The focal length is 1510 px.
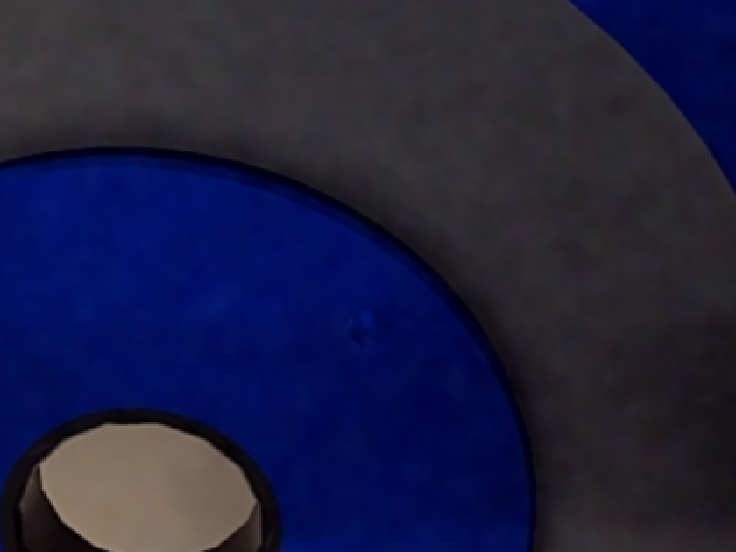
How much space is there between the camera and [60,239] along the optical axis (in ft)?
0.236

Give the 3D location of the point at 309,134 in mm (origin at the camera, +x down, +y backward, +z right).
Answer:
(-7, -72, -3)

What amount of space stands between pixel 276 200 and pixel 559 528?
2.5 cm

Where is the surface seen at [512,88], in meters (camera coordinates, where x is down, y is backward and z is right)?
(-0.009, -0.071, 0.007)

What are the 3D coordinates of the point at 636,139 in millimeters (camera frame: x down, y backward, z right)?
(-7, -72, 13)

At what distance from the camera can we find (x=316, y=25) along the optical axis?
0.069 m

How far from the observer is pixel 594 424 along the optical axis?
0.079 metres

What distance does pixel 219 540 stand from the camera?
162 millimetres

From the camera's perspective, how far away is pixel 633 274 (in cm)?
7.5

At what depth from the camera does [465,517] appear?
8.0cm

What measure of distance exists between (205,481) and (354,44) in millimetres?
93

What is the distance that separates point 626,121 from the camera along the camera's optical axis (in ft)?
0.236

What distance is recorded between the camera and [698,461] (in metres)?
0.080

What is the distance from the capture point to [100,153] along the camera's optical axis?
2.79 inches

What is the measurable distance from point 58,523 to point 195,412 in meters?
0.015
